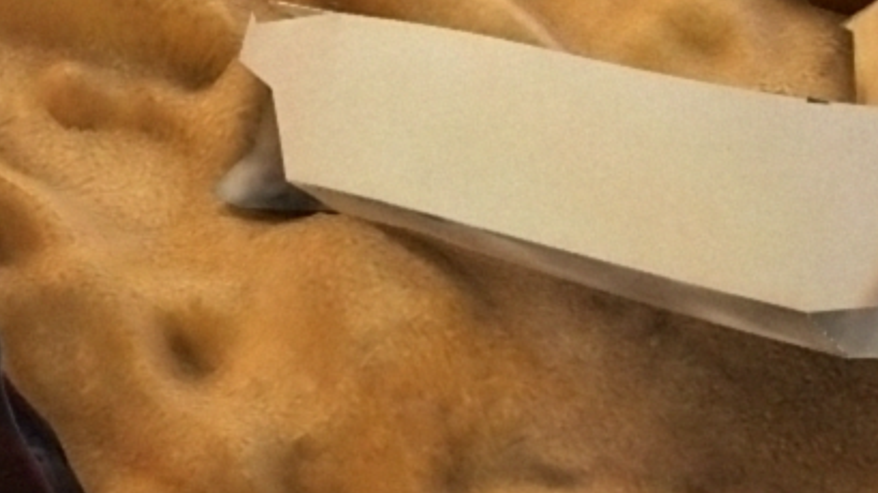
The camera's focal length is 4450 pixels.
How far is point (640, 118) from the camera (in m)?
1.12
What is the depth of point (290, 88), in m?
1.16
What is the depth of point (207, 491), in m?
1.11
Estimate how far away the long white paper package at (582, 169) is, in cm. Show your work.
Physical size: about 5.7 cm
Edge pixels: (556, 276), (609, 63)
Size in the image = sqrt((609 - 556)^2 + (276 - 63)^2) = 219 px
Distance = focal length * physical size / size in the image = 4450 * 5.7 / 219 = 115.8 cm
